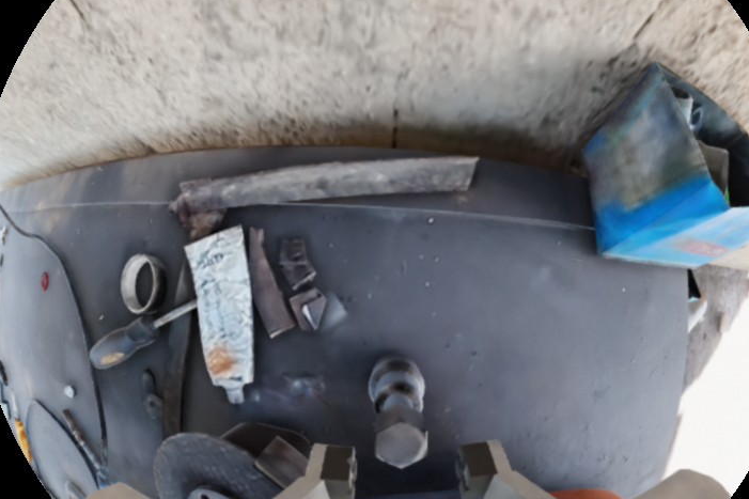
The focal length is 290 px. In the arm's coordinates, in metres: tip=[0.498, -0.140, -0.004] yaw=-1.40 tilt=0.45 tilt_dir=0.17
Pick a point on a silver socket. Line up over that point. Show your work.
Silver socket: at (391, 380)
Spot straight below the gripper: (403, 425)
Offset right in the image ≈ -0.005 m
Offset up in the image ≈ 0.021 m
Image right, in the arm's axes = (cos(yaw), sin(yaw)) = (cos(-1.40), sin(-1.40)) = (0.170, -0.985)
Image up, in the arm's axes = (-sin(yaw), cos(yaw)) = (0.985, 0.170)
Move = offset right × image right + offset up × image up = -0.005 × (0.170, -0.985) + 0.021 × (0.985, 0.170) = (0.020, 0.008) m
Goal = tip + move = (0.498, -0.140) + (0.020, 0.008) = (0.518, -0.132) m
Length of the move = √(0.020² + 0.008²) = 0.022 m
Lined up before moving (within 0.02 m)? 0.022 ≥ 0.02, so no
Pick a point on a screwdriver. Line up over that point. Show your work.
Screwdriver: at (143, 331)
Spot straight below the gripper: (403, 425)
Offset right in the image ≈ -0.207 m
Offset up in the image ≈ 0.025 m
Image right, in the arm's axes = (cos(yaw), sin(yaw)) = (cos(-1.40), sin(-1.40)) = (0.170, -0.985)
Image up, in the arm's axes = (-sin(yaw), cos(yaw)) = (0.985, 0.170)
Move = offset right × image right + offset up × image up = -0.207 × (0.170, -0.985) + 0.025 × (0.985, 0.170) = (-0.011, 0.208) m
Goal = tip + move = (0.498, -0.140) + (-0.011, 0.208) = (0.487, 0.068) m
Length of the move = √((-0.011)² + 0.208²) = 0.208 m
Lined up before moving (within 0.02 m)? 0.208 ≥ 0.02, so no
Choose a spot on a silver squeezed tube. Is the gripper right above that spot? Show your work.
Silver squeezed tube: at (224, 306)
Spot straight below the gripper: (403, 425)
Offset right in the image ≈ -0.124 m
Offset up in the image ≈ 0.054 m
Image right, in the arm's axes = (cos(yaw), sin(yaw)) = (cos(-1.40), sin(-1.40)) = (0.170, -0.985)
Image up, in the arm's axes = (-sin(yaw), cos(yaw)) = (0.985, 0.170)
Move = offset right × image right + offset up × image up = -0.124 × (0.170, -0.985) + 0.054 × (0.985, 0.170) = (0.032, 0.131) m
Goal = tip + move = (0.498, -0.140) + (0.032, 0.131) = (0.530, -0.009) m
Length of the move = √(0.032² + 0.131²) = 0.135 m
Lined up (within 0.02 m)? 0.135 ≥ 0.02, so no
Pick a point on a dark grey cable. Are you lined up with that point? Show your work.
Dark grey cable: at (88, 351)
Spot straight below the gripper: (403, 425)
Offset right in the image ≈ -0.327 m
Offset up in the image ≈ -0.014 m, after correcting for the viewing angle (in raw pixels, the point is above the landing spot)
Image right, in the arm's axes = (cos(yaw), sin(yaw)) = (cos(-1.40), sin(-1.40)) = (0.170, -0.985)
Image up, in the arm's axes = (-sin(yaw), cos(yaw)) = (0.985, 0.170)
Move = offset right × image right + offset up × image up = -0.327 × (0.170, -0.985) + (-0.014) × (0.985, 0.170) = (-0.069, 0.320) m
Goal = tip + move = (0.498, -0.140) + (-0.069, 0.320) = (0.429, 0.180) m
Length of the move = √((-0.069)² + 0.320²) = 0.327 m
Lined up (within 0.02 m)? 0.327 ≥ 0.02, so no
